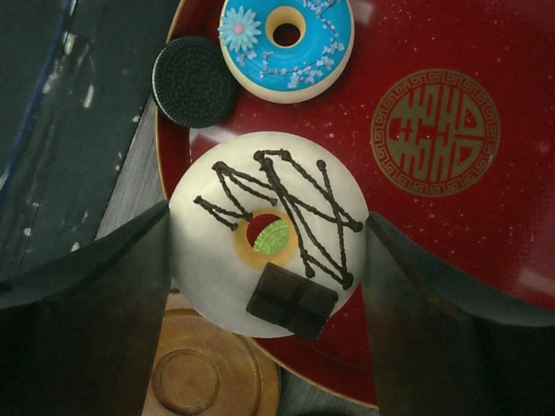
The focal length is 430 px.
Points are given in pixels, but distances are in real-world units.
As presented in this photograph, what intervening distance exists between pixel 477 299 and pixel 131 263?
0.077 m

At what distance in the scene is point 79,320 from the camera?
0.080 meters

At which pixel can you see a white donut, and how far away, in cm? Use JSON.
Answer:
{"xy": [268, 302], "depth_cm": 12.8}

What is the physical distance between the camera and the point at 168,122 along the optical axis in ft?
0.762

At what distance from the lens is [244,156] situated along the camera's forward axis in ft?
0.427

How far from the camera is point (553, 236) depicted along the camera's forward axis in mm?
240

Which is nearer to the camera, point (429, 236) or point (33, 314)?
point (33, 314)

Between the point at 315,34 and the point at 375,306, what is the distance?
14.1 centimetres

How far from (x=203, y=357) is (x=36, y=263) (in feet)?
0.382

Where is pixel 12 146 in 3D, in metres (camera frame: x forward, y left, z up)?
(0.255, 0.157, 0.036)

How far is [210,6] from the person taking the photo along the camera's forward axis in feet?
0.783

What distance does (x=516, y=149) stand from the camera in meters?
0.238

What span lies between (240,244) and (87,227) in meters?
0.156

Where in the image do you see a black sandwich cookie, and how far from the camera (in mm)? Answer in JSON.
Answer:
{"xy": [199, 81], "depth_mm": 224}

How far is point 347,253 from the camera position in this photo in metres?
0.132

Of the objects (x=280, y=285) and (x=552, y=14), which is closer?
(x=280, y=285)

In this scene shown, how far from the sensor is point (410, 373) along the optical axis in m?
0.093

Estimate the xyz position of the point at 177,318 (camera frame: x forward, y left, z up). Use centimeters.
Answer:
(25.1, 5.8, -6.5)

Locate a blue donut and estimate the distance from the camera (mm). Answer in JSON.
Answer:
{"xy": [318, 30], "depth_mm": 208}
